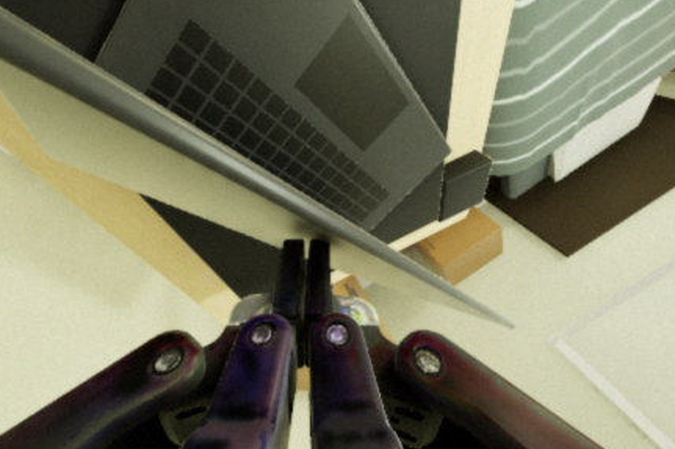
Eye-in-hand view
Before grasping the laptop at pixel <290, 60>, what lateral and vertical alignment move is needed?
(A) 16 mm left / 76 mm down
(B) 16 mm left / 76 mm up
B
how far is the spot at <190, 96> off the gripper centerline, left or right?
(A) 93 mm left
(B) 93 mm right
A
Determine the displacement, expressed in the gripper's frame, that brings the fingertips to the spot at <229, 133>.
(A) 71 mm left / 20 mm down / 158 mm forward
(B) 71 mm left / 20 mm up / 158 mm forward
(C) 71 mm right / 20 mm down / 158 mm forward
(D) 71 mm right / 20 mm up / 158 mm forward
B
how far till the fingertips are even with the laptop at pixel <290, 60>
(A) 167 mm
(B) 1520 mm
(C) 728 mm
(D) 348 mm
A
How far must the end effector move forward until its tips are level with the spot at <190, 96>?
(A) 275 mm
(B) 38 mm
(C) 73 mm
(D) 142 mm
D
